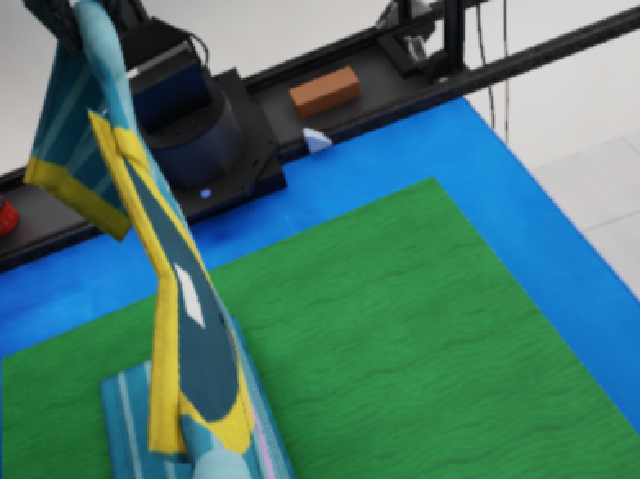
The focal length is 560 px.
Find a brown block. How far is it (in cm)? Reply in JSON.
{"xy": [347, 90], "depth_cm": 75.9}
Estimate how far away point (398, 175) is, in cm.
67.0
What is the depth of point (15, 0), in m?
0.90
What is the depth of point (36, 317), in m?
0.71
